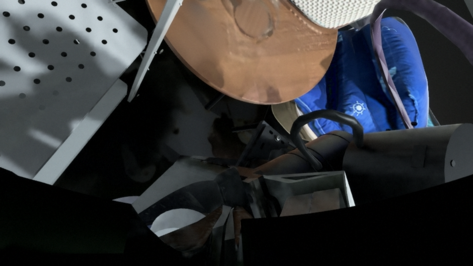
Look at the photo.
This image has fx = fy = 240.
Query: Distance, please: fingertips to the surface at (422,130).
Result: about 115 mm
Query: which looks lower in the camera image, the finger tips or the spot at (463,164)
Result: the finger tips
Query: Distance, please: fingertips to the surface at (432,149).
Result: about 104 mm
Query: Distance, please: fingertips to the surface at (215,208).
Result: about 19 mm
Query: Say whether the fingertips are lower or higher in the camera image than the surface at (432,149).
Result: lower
